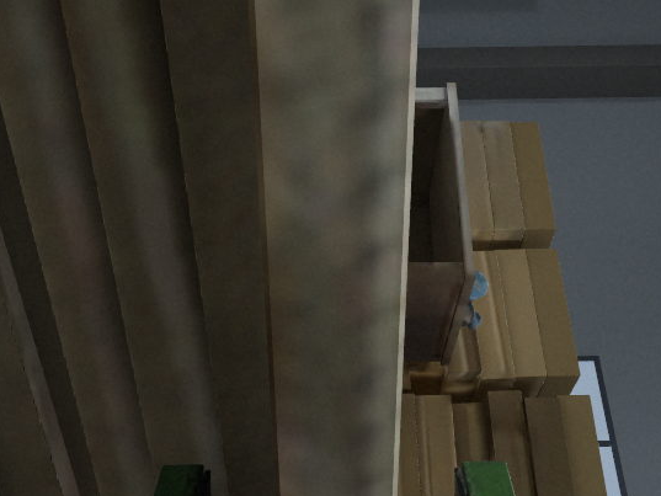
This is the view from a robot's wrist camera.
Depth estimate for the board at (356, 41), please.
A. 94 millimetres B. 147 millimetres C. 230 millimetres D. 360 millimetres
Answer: A
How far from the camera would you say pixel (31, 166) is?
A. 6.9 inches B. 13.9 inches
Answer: A
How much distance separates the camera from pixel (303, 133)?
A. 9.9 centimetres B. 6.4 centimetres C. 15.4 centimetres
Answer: A
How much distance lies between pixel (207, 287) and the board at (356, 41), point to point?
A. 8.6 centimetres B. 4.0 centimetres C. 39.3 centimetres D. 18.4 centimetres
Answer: A
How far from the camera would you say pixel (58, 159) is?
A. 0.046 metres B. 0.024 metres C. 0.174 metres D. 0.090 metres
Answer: C
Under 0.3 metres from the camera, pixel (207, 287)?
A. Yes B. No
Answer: A
